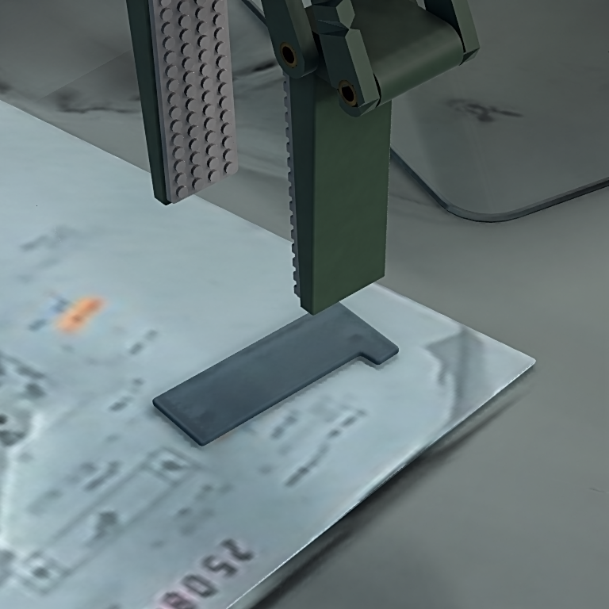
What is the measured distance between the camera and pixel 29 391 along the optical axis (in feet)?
2.053

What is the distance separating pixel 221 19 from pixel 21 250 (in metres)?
0.139

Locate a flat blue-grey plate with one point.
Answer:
(251,373)

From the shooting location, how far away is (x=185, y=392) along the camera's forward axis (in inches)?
24.34

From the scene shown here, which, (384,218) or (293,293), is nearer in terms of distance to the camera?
(384,218)

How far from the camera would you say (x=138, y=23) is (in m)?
0.556

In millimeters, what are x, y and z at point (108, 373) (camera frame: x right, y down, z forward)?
(-54, 19, 630)

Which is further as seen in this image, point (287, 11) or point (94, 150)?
point (94, 150)

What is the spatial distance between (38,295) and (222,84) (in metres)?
0.113

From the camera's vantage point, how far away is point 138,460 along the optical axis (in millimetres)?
603

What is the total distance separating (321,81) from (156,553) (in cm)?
13.8

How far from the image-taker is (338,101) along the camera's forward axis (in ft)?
1.683

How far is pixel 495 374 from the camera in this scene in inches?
24.57

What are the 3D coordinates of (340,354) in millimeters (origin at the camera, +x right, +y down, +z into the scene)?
(10, 14, 628)

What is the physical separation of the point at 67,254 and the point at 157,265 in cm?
2.8

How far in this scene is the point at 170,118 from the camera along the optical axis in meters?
0.570

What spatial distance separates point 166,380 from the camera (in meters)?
0.627

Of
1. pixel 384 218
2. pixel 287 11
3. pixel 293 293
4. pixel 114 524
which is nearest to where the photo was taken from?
pixel 287 11
